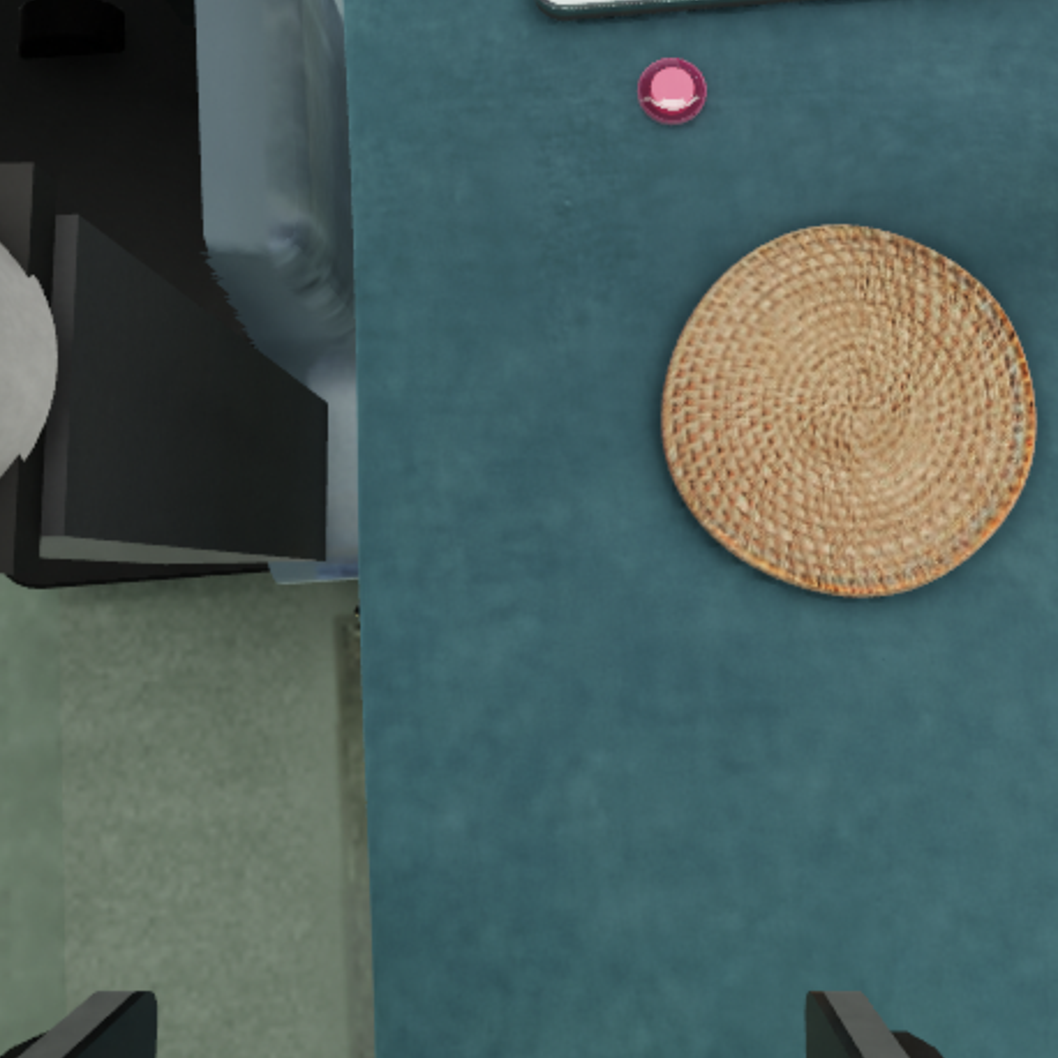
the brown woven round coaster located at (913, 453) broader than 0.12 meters yes
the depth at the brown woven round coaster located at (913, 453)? 455 millimeters
